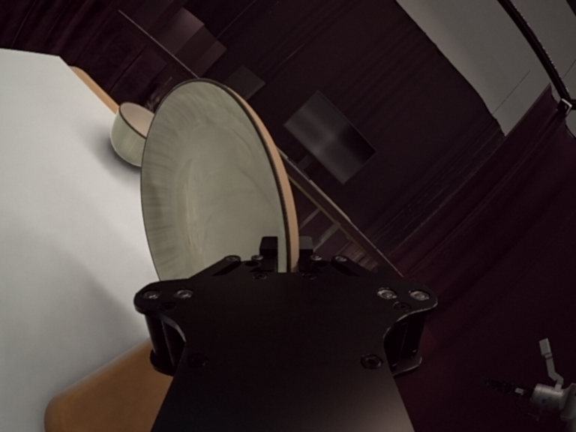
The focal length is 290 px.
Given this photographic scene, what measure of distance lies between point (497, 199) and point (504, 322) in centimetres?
59.7

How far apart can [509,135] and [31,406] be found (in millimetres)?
1864

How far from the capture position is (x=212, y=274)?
0.10 meters

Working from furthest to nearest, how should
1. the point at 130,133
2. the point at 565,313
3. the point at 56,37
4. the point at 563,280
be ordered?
the point at 56,37 > the point at 563,280 > the point at 565,313 > the point at 130,133

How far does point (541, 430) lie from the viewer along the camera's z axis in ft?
1.83

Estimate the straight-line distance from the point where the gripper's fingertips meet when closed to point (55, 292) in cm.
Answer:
19.7

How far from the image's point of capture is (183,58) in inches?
63.96

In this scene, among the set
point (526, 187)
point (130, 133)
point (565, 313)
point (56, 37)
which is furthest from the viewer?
point (526, 187)

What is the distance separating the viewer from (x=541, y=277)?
99.0 cm

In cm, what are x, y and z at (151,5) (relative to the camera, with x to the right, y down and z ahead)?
(-76.9, -118.2, 123.2)

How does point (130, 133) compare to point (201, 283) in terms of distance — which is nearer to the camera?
point (201, 283)

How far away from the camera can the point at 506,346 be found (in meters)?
0.94

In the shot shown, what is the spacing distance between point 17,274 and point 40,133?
0.22m

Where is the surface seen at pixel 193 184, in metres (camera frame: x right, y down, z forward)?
(-0.069, -0.023, 0.205)

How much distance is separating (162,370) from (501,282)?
1649mm

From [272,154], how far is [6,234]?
0.24m

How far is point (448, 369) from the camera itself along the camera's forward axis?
1.09m

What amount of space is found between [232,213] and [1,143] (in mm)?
297

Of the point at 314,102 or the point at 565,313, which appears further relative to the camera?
the point at 314,102

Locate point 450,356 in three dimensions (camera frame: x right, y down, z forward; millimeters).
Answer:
(762, 660, 1127)

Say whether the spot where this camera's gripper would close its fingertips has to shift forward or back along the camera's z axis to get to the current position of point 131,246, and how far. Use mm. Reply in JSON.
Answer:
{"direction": "forward", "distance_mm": 152}

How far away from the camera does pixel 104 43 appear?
1.27 metres

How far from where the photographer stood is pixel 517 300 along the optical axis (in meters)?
1.03

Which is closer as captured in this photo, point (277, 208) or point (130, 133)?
point (277, 208)

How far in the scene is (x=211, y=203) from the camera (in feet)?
0.62

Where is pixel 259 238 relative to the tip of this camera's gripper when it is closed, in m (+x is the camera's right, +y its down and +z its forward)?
(-0.015, -0.006, 0.014)

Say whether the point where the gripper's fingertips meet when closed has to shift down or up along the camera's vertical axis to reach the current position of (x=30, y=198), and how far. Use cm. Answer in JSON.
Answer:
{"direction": "up", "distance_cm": 3.6}
